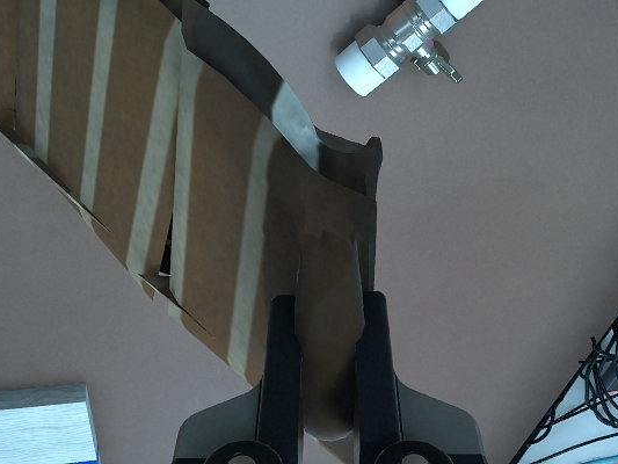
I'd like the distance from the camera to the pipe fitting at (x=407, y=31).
43.9 centimetres
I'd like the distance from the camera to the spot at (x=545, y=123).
55.5 centimetres
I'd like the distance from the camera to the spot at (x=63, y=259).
56.7 centimetres
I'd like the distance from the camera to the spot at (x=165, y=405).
74.3 centimetres
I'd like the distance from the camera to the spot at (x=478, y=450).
11.1 centimetres
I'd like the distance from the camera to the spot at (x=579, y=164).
59.4 centimetres
